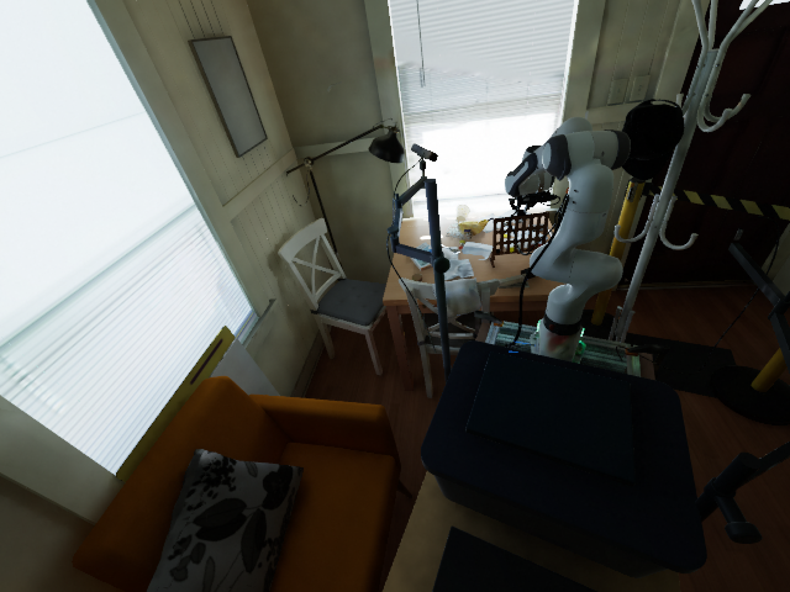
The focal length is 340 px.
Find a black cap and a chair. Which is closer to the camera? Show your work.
Black cap: pixel (659, 135), depth ≈ 112.7 cm
Chair: pixel (342, 307), depth ≈ 210.7 cm
Compare the depths: 112.7 < 210.7
Closer to the camera: black cap
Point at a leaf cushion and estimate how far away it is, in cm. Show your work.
Position in the image: (246, 527)
Edges: (171, 514), (282, 545)
Apparent size = √((282 - 171)² + (545 - 514)²) = 115 px
Actual size ≈ 37.6 cm
Distance from the camera = focal length · actual size / apparent size = 340 · 37.6 / 115 = 111.2 cm
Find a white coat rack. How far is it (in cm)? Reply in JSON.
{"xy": [662, 207], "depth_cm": 133.8}
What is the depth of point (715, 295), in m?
2.364
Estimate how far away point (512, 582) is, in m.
0.732
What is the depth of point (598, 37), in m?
1.660
